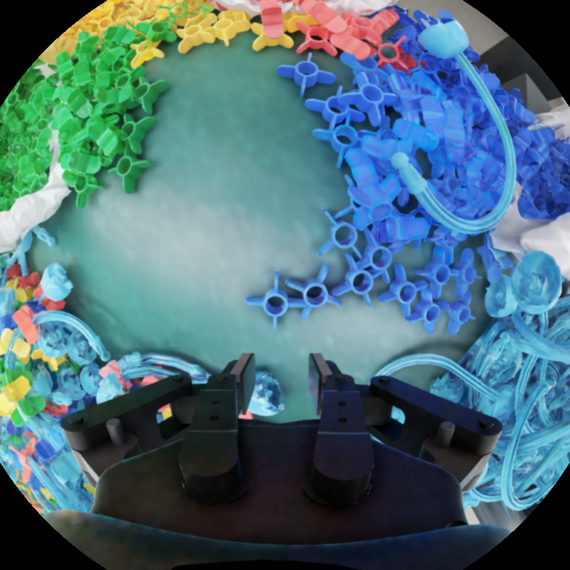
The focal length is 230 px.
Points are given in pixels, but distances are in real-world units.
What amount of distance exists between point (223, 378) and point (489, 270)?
24.0 cm

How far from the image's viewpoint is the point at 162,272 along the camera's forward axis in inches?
8.46

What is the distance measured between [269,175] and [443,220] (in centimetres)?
15.0

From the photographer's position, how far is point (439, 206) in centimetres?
13.6

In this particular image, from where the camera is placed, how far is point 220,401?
6.2cm

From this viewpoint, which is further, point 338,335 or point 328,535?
point 338,335

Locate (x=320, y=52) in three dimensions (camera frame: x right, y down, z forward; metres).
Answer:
(0.038, -0.245, 0.153)

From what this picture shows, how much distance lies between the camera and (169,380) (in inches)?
3.27

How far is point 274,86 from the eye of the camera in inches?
6.57

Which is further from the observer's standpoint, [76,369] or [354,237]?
[76,369]

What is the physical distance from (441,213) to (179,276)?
238 millimetres

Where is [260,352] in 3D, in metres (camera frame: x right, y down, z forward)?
(-0.026, 0.071, 0.236)

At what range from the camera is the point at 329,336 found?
23.2 centimetres

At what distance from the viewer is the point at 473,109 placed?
0.130m

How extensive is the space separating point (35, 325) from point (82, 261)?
102mm

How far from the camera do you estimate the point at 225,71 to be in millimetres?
160

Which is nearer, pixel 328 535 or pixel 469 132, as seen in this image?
pixel 328 535
